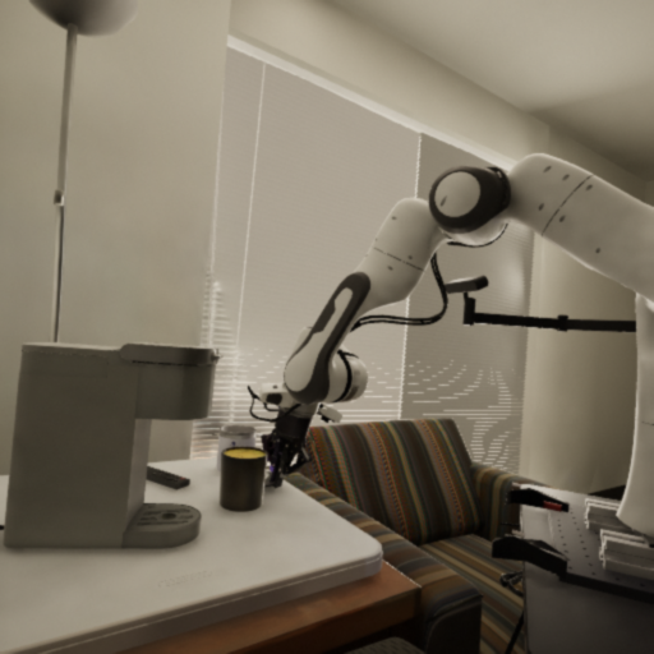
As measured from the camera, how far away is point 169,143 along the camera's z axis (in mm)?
1495

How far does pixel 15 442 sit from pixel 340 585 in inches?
20.73

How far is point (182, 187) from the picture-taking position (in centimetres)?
152.0

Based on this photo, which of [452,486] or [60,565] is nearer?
[60,565]

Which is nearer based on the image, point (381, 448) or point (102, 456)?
point (102, 456)

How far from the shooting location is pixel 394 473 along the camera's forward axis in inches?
51.81

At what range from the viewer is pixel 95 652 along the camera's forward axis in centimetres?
47.5

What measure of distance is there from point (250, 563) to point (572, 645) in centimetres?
41.2

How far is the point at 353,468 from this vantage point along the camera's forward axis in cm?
125.8

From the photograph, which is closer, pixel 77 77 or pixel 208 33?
pixel 77 77

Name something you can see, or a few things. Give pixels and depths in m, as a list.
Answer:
- dark cylindrical container [244,465]: 0.821 m
- gray coffee maker [58,413]: 0.640 m
- black remote control [157,473]: 0.965 m

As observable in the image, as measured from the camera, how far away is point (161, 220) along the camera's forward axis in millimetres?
1485

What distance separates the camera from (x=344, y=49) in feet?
6.166

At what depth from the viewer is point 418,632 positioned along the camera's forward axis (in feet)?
2.297

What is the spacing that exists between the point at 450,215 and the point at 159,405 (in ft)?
1.726

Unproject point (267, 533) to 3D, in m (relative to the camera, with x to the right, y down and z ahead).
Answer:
(-0.101, 0.349, 0.744)

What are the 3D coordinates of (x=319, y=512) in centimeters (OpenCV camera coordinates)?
(-1.4, 35.9, 84.8)

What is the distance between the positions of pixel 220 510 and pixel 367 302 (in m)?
0.477
